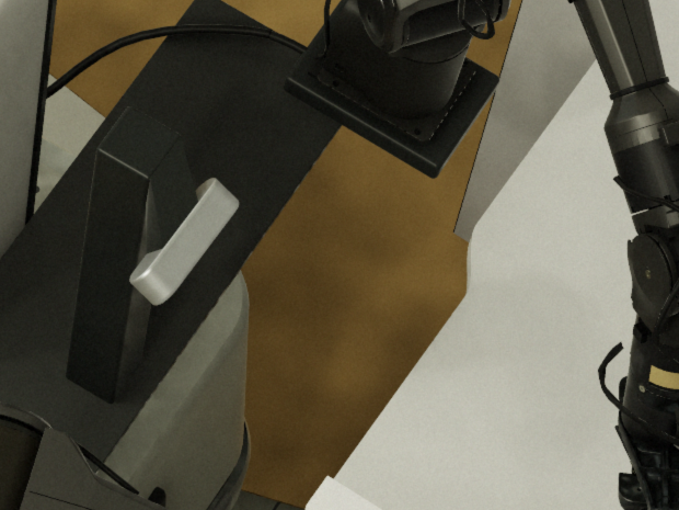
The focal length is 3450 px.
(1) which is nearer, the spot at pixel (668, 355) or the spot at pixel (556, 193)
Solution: It's the spot at pixel (668, 355).
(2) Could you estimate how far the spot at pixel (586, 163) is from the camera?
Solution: The spot at pixel (586, 163) sits about 8.5 feet away.
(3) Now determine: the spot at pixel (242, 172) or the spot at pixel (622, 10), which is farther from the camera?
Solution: It's the spot at pixel (242, 172).
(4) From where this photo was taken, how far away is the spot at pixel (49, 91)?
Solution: About 8.4 feet.
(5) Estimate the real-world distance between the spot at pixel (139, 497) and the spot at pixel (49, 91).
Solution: Straight line: 2.4 feet.
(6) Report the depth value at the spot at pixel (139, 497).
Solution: Its depth is about 6.2 feet.
